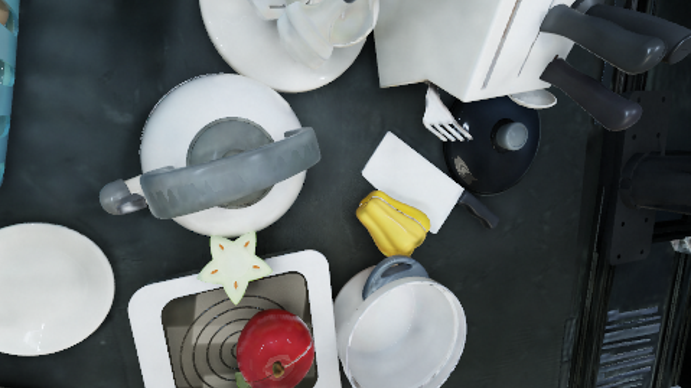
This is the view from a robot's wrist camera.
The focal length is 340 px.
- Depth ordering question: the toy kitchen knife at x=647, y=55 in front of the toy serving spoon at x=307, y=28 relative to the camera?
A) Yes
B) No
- A
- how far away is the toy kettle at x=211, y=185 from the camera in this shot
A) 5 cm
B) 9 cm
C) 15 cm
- C
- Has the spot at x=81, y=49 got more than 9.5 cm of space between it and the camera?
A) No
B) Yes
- B
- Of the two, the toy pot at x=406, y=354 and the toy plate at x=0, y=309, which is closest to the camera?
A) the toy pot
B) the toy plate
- B
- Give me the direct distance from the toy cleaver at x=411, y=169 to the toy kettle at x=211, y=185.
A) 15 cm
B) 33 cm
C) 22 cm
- C
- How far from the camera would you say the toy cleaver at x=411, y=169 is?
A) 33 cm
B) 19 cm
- A
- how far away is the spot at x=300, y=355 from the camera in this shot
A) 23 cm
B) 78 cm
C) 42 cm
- A
